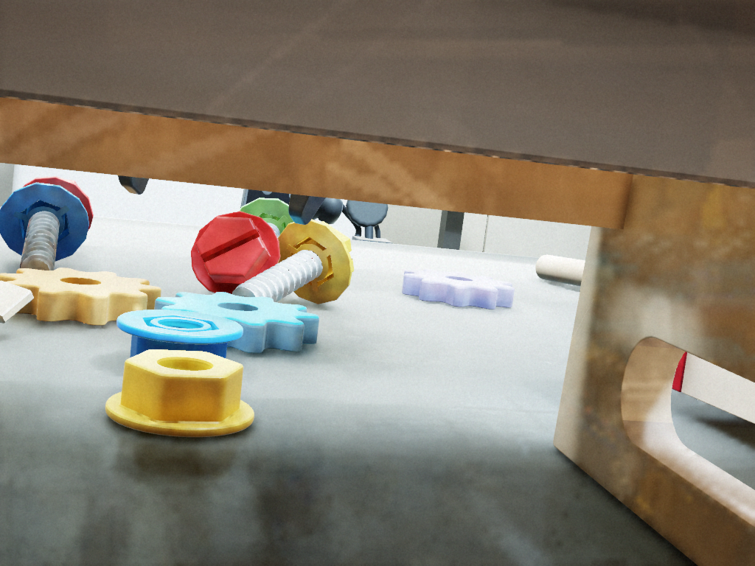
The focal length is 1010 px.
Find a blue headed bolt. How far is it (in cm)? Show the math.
Location: (58, 224)
Edge pixels: (7, 245), (81, 202)
Size in the image = √((81 − 7)² + (245 − 202)²) = 86 px
True size ≈ 3.6 cm
Depth = focal length × true size / size in the image = 1010 × 3.6 / 86 = 42.3 cm
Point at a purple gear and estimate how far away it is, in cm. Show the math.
Location: (433, 284)
Edge pixels: (403, 281), (513, 297)
Size in the image = √((513 − 403)² + (297 − 281)²) = 111 px
True size ≈ 5.2 cm
Depth = focal length × true size / size in the image = 1010 × 5.2 / 111 = 47.3 cm
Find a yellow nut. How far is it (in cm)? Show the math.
Location: (183, 396)
Edge pixels: (121, 391), (241, 396)
Size in the image = √((241 − 121)² + (396 − 391)²) = 120 px
True size ≈ 2.7 cm
Depth = focal length × true size / size in the image = 1010 × 2.7 / 120 = 22.7 cm
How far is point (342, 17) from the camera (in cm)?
10.2
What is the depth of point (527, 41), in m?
0.106
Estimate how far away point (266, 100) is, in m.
0.101
